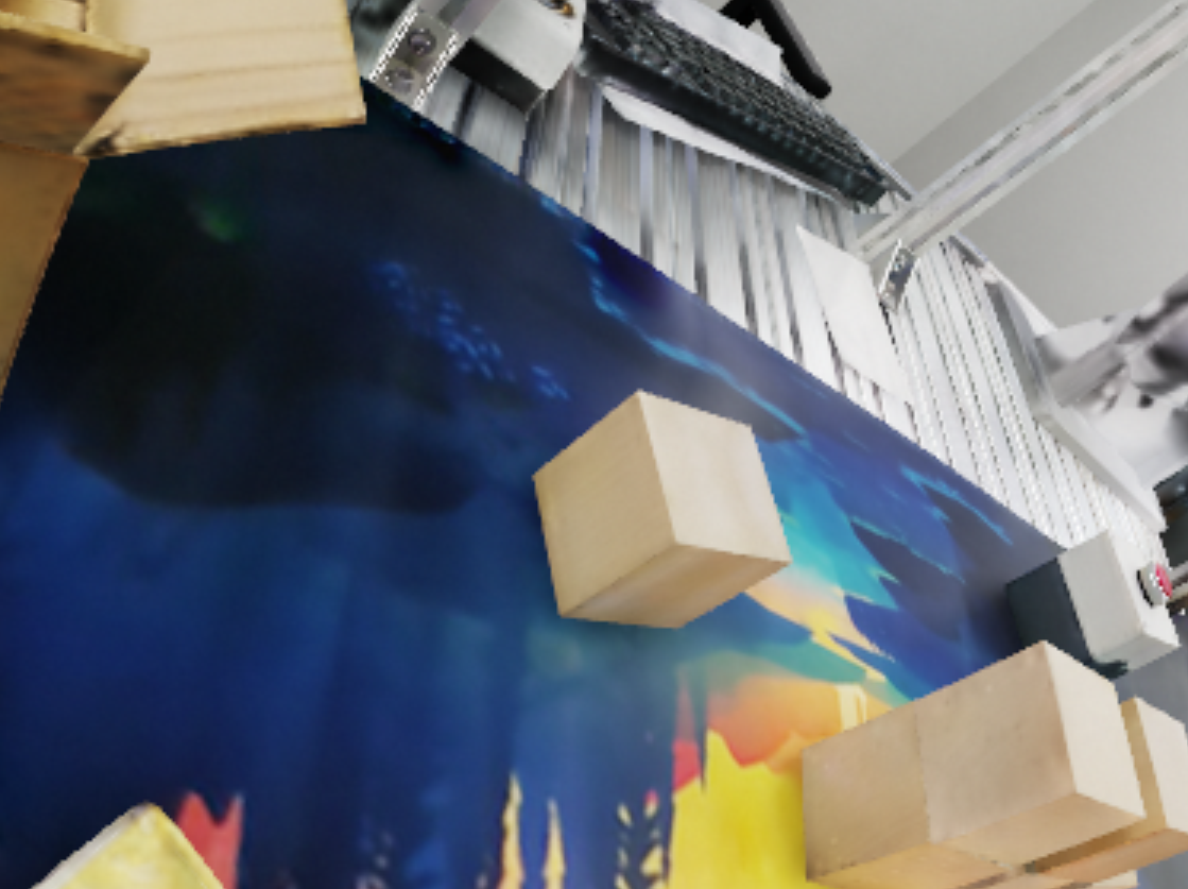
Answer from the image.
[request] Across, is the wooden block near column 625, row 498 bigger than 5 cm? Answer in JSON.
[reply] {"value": true}
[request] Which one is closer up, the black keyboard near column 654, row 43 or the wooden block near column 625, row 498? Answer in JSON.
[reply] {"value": "wooden block"}
